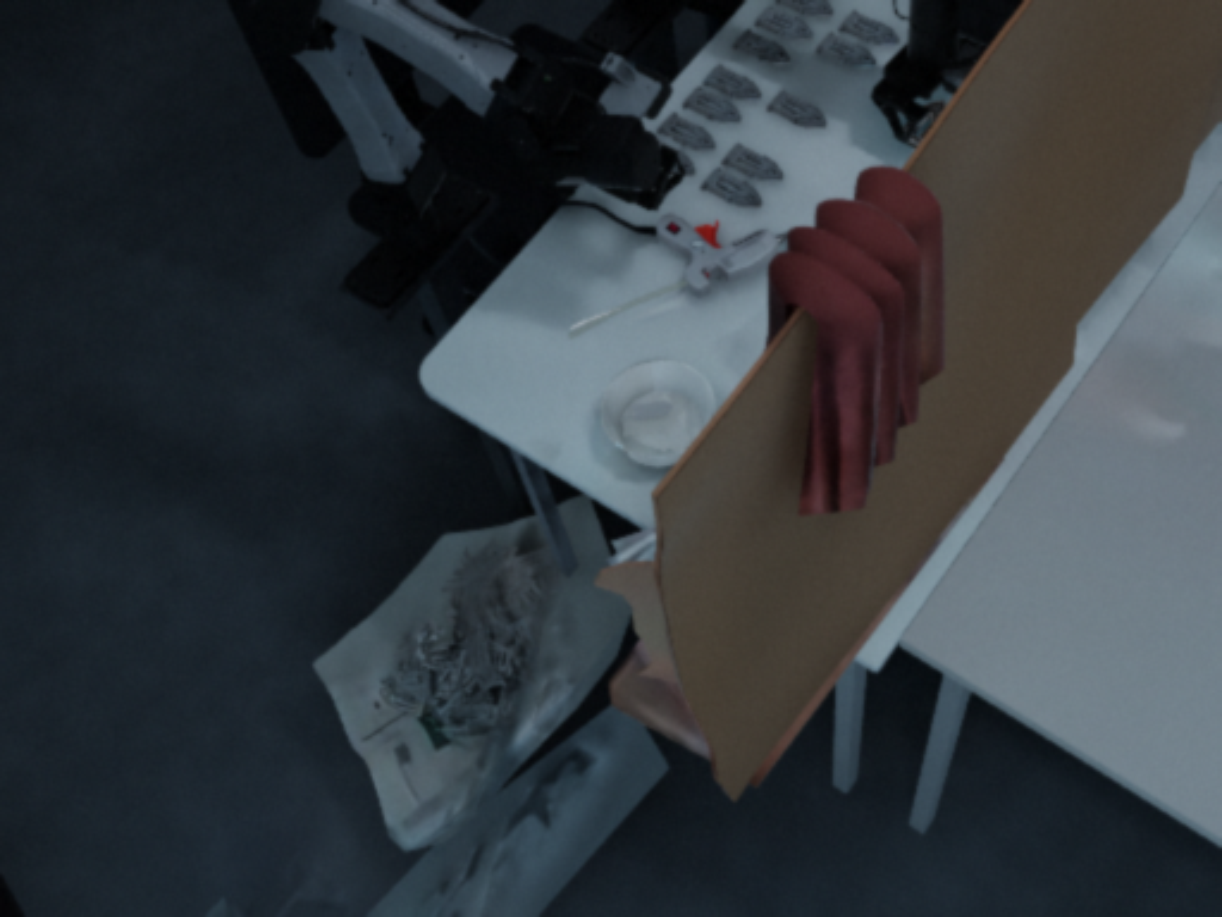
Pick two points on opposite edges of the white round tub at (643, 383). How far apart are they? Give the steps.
Real size ≈ 11.4 cm
Edges: (623, 448), (689, 365)
Size in the image = √((689 - 623)² + (448 - 365)²) = 106 px
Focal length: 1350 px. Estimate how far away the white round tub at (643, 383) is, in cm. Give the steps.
Distance = focal length · real size / size in the image = 1350 · 11.4 / 106 = 145.2 cm
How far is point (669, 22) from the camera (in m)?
1.766
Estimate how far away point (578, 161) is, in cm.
132.1
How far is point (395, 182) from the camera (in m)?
1.479
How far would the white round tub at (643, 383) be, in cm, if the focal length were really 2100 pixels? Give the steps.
Distance = focal length · real size / size in the image = 2100 · 11.4 / 106 = 225.8 cm
